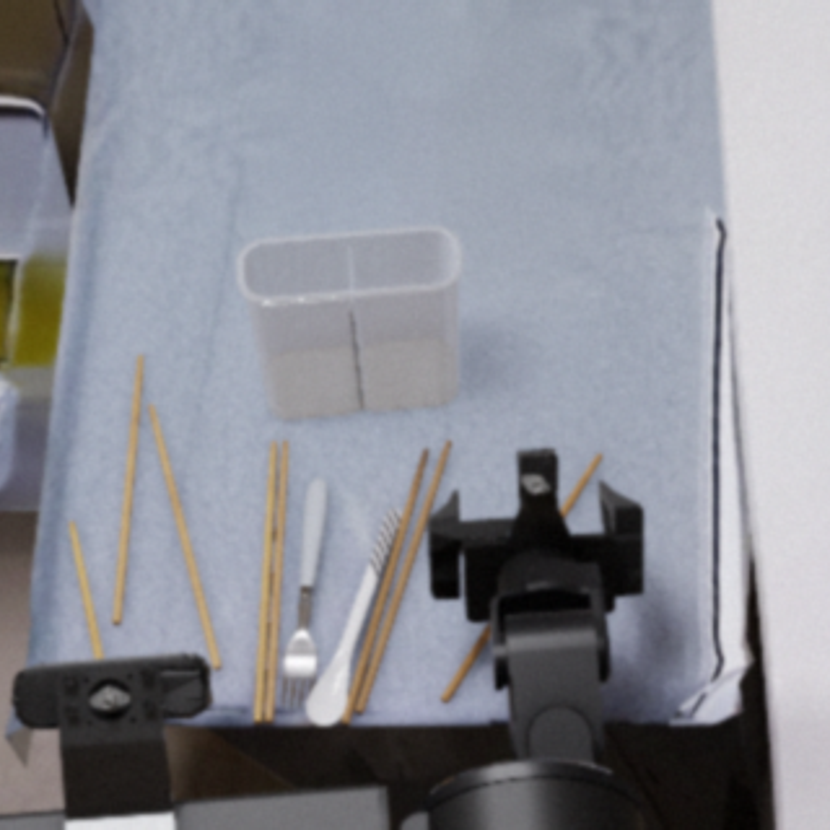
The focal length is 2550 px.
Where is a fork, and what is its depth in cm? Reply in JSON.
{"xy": [299, 660], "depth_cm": 182.4}
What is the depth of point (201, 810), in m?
1.255
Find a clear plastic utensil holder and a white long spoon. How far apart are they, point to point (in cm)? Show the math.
Clear plastic utensil holder: pixel (387, 351), depth ≈ 188.7 cm
White long spoon: pixel (320, 706), depth ≈ 180.1 cm
Gap in the image plane ≈ 25.6 cm
Depth gap = 188.7 − 180.1 = 8.6 cm
Total distance = √(gap in the image plane² + depth gap²) = √(25.6² + 8.6²) = 27.0 cm
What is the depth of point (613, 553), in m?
1.717
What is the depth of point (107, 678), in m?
1.242
